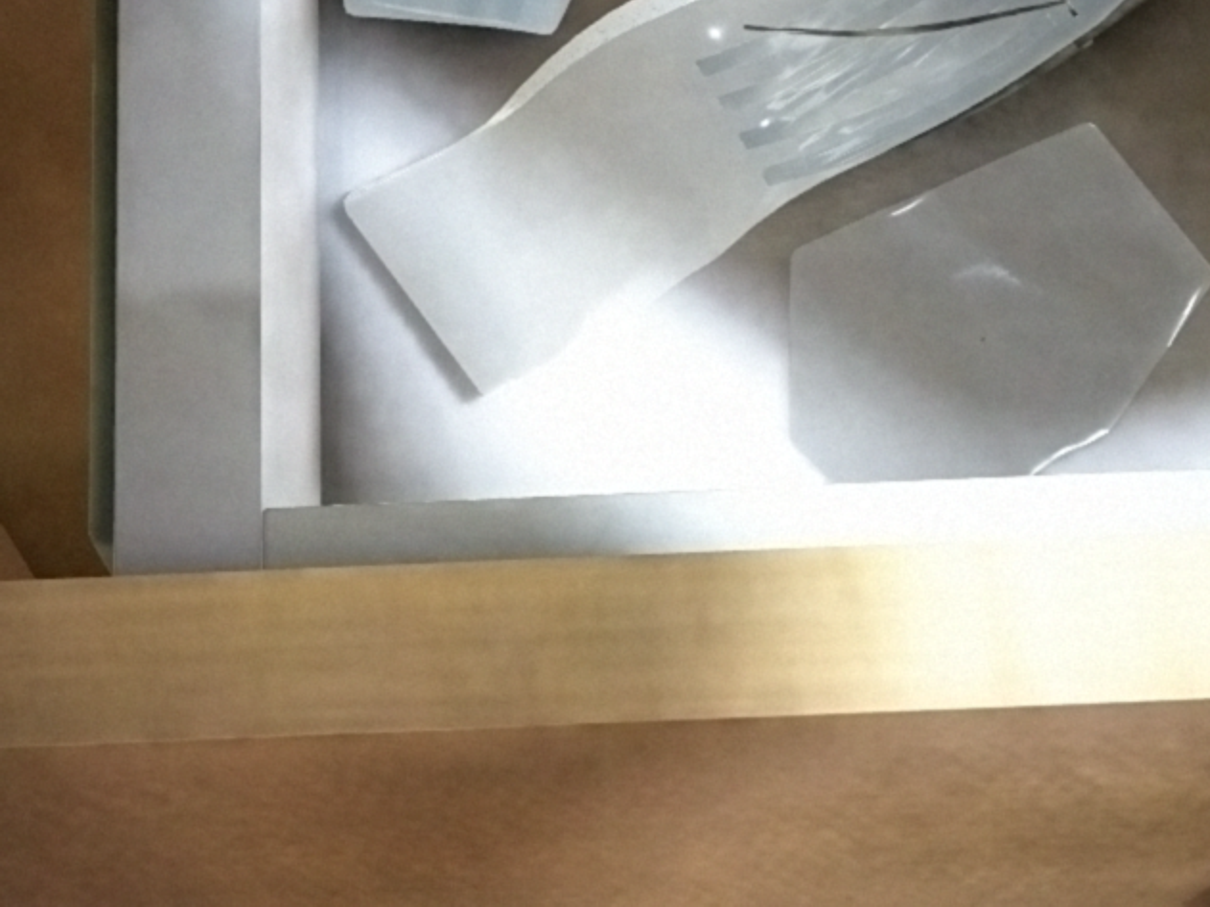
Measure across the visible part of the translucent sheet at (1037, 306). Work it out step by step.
Actual size ≈ 5.3 cm
Opposite edges: (788, 416), (1190, 240)
Apparent size = √((1190 - 788)² + (416 - 240)²) = 439 px
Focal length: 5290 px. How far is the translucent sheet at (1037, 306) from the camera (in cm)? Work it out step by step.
Distance = focal length × actual size / apparent size = 5290 × 5.3 / 439 = 63.9 cm
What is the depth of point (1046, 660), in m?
0.541
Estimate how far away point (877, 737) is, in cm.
55.1
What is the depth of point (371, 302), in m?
0.645
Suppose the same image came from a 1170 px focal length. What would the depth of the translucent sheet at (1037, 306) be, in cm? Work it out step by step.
Distance = focal length × actual size / apparent size = 1170 × 5.3 / 439 = 14.1 cm
